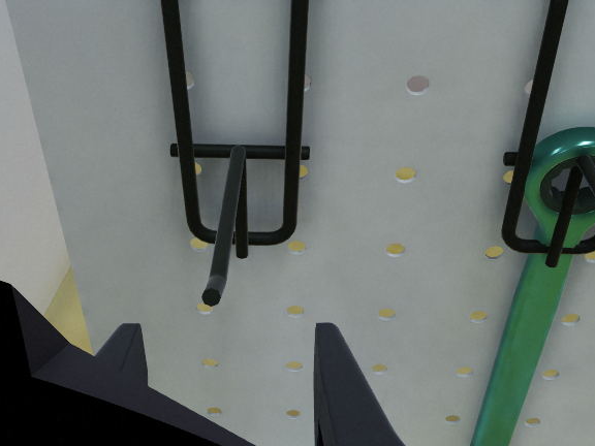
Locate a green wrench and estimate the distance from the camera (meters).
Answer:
(507,408), 0.261 meters

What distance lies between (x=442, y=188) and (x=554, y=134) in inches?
1.14

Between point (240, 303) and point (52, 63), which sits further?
point (240, 303)

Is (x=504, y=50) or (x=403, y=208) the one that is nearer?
(x=504, y=50)

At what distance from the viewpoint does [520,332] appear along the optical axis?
235 mm

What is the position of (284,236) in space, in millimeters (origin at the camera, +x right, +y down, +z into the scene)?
(-3, 3, 209)

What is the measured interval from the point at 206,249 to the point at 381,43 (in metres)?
0.076

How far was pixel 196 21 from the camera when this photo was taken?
176mm

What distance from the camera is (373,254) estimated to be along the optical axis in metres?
0.222

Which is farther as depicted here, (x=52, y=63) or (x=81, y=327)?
(x=81, y=327)

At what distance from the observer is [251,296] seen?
9.26 inches

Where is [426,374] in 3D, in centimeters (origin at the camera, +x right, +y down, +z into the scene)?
(3.9, 4.6, 25.8)

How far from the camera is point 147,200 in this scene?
0.211 metres

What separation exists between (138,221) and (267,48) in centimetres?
6.2

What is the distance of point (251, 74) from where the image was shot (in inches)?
7.26

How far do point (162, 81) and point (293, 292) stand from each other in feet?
0.247

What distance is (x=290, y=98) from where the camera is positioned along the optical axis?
0.600 feet

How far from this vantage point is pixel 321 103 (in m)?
0.189
